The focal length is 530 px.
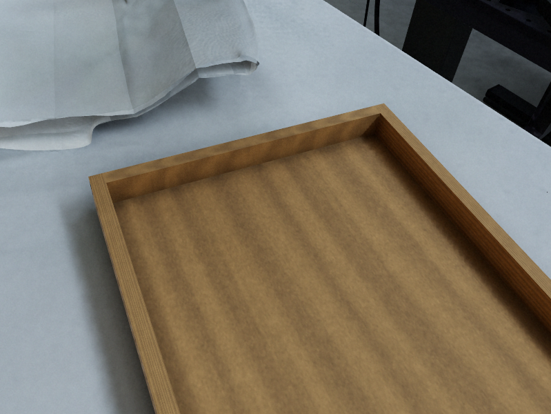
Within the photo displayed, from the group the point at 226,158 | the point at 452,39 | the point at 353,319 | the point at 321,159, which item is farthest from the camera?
the point at 452,39

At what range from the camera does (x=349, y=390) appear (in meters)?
0.238

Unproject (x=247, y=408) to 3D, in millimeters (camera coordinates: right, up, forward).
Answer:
(-12, -84, 229)

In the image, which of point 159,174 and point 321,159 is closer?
point 159,174

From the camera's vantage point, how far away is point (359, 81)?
0.403m

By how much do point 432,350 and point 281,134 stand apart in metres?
0.143

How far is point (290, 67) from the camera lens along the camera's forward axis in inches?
16.07

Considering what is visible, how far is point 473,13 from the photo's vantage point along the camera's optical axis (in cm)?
69.4

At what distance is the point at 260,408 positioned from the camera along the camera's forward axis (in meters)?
0.230

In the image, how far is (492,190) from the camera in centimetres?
33.8

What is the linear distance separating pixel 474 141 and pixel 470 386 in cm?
18.0

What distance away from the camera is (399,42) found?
6.752 feet

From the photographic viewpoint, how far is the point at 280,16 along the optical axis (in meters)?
0.459

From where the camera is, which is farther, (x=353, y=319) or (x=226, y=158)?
(x=226, y=158)

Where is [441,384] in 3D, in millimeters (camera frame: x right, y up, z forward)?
(72, -77, 244)

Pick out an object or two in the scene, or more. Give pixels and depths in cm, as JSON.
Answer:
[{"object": "wooden tray wall", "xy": [189, 163], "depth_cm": 29.8}, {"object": "white serviette", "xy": [78, 34], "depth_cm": 39.0}]

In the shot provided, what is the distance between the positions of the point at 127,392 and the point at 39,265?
0.279ft

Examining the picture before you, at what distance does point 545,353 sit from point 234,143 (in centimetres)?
18.8
